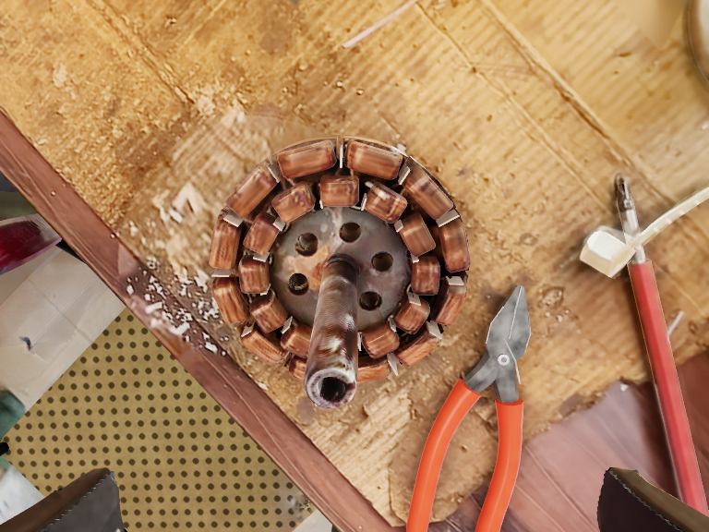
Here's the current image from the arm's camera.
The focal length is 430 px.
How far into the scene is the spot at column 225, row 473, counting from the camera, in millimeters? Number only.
749
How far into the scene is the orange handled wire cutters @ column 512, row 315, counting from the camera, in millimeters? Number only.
243
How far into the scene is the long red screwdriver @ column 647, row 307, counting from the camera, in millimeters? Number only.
239
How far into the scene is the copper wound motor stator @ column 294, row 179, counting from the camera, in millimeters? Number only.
198
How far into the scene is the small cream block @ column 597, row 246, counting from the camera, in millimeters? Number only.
234
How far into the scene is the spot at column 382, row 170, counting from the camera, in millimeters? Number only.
187
